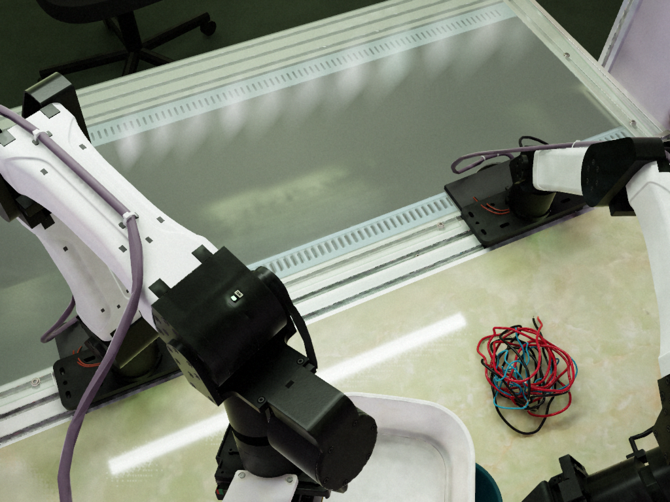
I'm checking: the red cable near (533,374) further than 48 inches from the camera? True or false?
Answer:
False
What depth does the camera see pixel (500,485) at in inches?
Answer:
Approximately 32.4 inches
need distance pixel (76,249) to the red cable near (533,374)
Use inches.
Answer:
Approximately 21.4 inches
